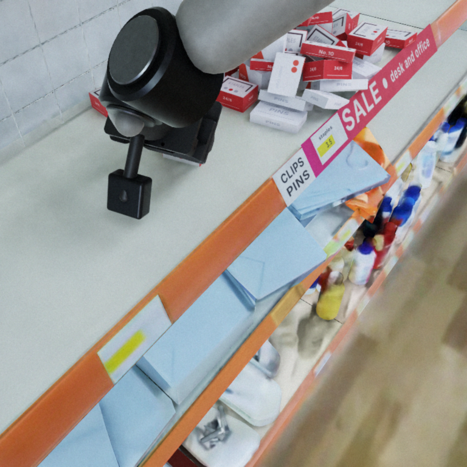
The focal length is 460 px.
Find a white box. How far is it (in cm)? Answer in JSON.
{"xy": [285, 85], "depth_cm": 61.0}
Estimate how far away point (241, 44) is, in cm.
27.4
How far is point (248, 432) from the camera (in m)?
1.183
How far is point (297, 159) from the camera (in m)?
0.569
